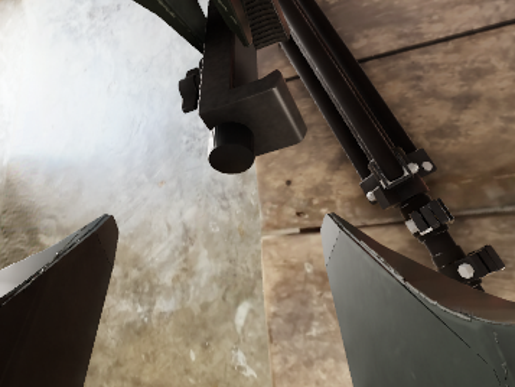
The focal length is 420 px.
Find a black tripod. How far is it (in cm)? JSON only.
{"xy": [319, 68], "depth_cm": 34.9}
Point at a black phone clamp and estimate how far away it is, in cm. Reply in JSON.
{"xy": [237, 140], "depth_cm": 14.8}
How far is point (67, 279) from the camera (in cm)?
10.7
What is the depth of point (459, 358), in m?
0.067
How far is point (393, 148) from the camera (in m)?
0.326
